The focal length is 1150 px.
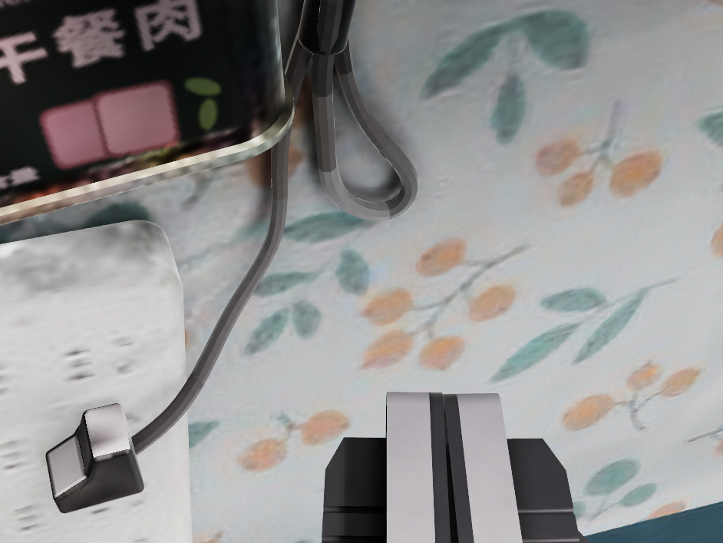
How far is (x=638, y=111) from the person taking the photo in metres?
0.393

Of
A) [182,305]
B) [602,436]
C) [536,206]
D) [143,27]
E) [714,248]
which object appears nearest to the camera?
[143,27]

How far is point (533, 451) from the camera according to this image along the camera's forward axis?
0.133m

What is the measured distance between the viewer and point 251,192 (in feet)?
1.188

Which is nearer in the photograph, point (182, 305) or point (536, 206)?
point (182, 305)

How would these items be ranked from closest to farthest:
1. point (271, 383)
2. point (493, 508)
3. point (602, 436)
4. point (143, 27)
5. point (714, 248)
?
point (493, 508) < point (143, 27) < point (271, 383) < point (714, 248) < point (602, 436)

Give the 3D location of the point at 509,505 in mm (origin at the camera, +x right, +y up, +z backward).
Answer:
(16, -25, -122)

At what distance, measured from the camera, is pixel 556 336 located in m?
0.484

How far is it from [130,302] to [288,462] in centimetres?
17.2

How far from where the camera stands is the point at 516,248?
0.429 m

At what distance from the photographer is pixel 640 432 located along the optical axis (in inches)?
22.73

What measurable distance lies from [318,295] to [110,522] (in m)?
0.116

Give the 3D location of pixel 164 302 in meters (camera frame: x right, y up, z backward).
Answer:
(-0.059, -0.009, -0.343)

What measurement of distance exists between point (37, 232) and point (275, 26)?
0.407ft

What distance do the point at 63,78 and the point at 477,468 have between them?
0.150 metres

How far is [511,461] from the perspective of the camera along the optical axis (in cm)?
13.2

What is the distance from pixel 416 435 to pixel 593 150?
11.33 inches

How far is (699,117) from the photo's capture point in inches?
16.01

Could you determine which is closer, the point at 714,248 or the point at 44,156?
the point at 44,156

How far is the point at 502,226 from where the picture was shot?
1.366 feet

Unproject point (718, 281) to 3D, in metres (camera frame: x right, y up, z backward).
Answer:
(0.153, -0.004, -0.493)

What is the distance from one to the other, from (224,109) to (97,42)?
35 mm

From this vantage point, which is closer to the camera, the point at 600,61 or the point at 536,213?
the point at 600,61
